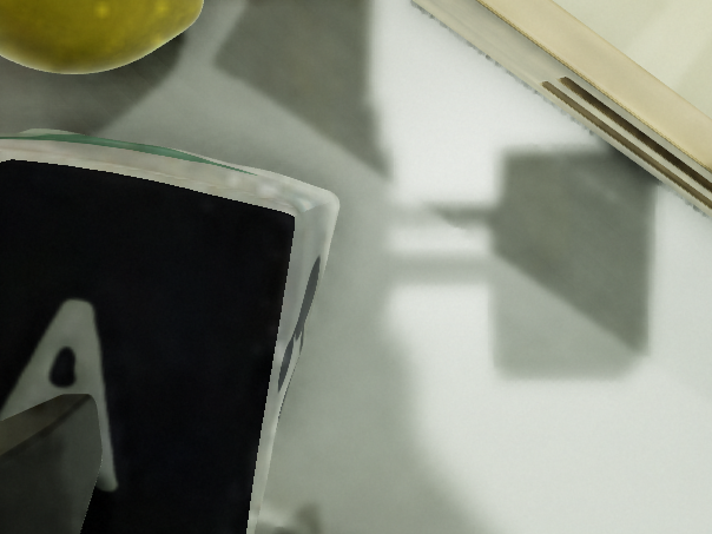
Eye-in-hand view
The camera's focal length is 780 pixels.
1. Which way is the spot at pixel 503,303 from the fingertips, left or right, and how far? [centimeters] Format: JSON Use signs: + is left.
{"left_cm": -3.5}
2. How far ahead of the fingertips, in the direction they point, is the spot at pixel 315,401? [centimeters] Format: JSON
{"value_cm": 11.6}
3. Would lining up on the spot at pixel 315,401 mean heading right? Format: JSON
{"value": false}
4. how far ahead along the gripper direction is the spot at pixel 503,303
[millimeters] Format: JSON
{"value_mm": 118}
